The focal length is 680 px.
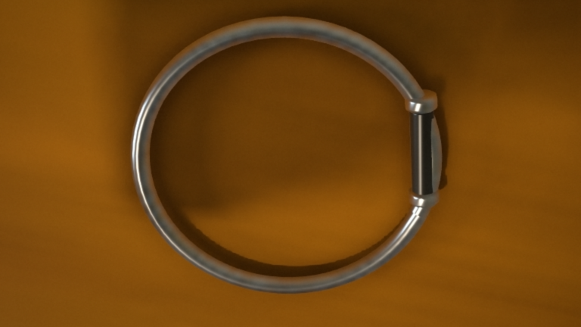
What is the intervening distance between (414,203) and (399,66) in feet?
0.079

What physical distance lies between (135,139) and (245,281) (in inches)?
1.29

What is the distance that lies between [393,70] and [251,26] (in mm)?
22

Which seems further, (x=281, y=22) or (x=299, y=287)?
(x=299, y=287)

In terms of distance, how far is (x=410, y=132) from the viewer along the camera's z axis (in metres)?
0.108

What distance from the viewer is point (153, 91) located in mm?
105

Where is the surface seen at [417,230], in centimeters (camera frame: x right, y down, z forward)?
(2.2, 1.2, 11.6)

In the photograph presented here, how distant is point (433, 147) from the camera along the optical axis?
0.355 ft

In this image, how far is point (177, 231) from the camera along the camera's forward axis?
118mm

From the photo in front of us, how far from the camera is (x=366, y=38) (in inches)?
4.01

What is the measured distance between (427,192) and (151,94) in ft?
0.155

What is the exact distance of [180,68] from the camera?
0.103 meters

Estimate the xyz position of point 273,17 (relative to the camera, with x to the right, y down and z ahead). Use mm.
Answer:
(-3, -22, 101)

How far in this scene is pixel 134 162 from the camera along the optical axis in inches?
4.36

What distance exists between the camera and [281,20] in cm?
10.0

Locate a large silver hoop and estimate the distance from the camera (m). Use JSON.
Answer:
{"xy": [422, 119], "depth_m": 0.106}
